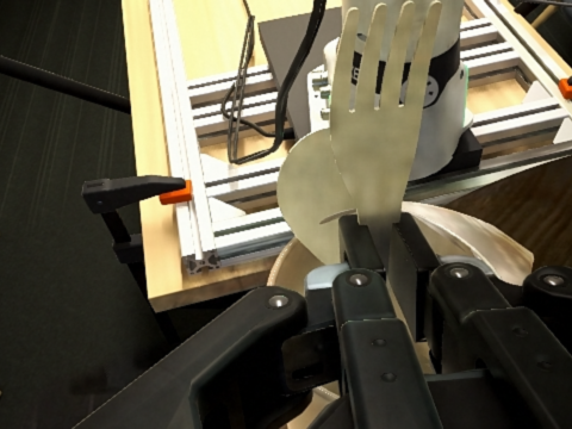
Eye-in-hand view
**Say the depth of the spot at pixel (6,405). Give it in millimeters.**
I'd estimate 1381 millimetres.

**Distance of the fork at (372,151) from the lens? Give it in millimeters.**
Close to 158 millimetres.

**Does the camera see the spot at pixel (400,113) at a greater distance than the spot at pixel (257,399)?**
yes

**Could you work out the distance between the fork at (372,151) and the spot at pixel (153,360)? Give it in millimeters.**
roughly 1369 millimetres

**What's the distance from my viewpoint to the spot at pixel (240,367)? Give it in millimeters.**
The depth is 109 millimetres.

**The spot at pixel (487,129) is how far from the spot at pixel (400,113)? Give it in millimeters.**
I'd say 580 millimetres.

